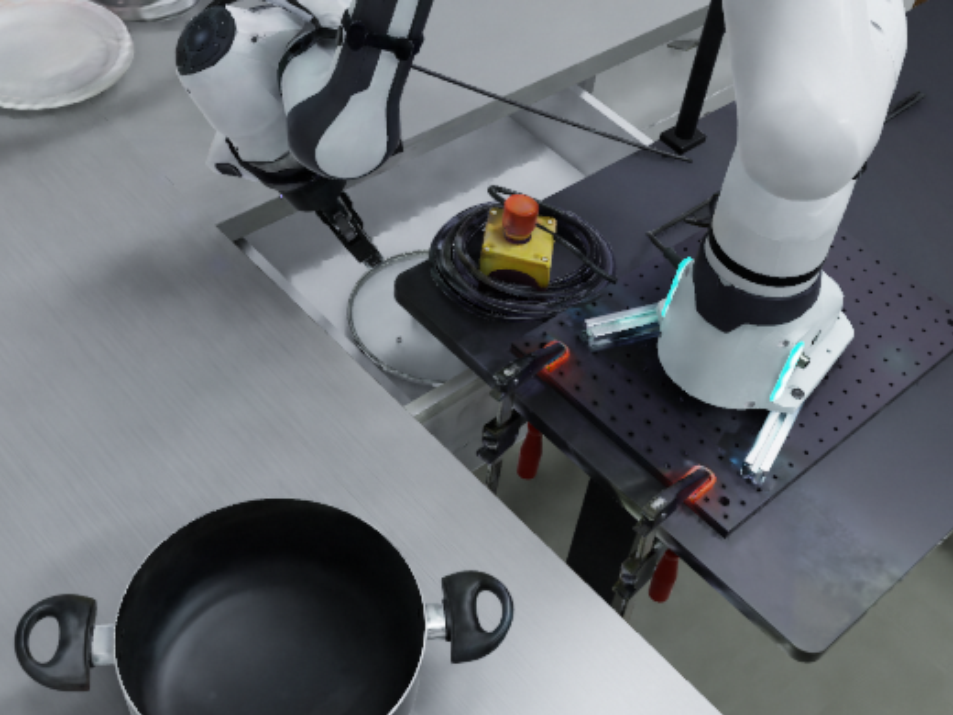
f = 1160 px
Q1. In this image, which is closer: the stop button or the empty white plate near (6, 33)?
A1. stop button

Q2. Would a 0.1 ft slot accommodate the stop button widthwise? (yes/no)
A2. No.

